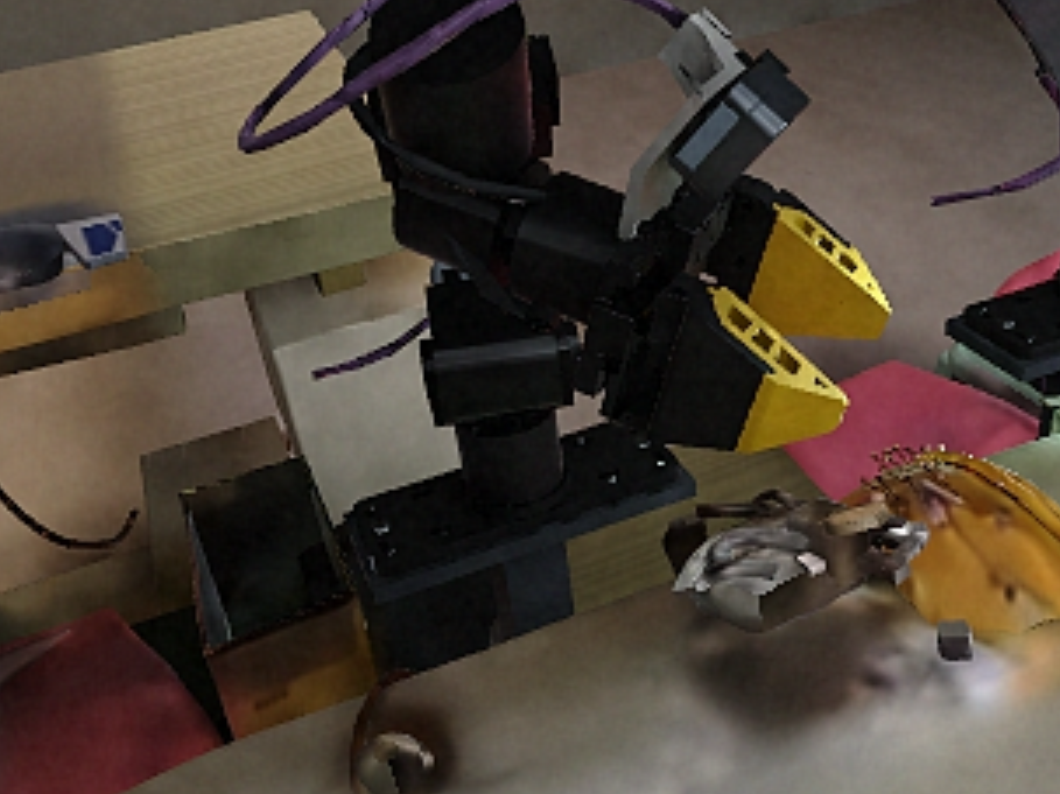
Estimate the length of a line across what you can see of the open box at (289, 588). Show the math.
Real span ≈ 12.2 cm
Edge pixels: (199, 619), (349, 569)
Span in the image = √((349 - 199)² + (619 - 569)²) = 158 px
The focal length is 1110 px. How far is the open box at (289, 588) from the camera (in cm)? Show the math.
Depth = focal length × real span / span in the image = 1110 × 12.2 / 158 = 85.7 cm
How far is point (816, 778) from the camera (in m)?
0.26
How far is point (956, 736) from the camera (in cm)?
27.2
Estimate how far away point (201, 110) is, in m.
1.30
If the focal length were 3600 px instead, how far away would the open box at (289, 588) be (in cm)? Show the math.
Depth = focal length × real span / span in the image = 3600 × 12.2 / 158 = 278.0 cm
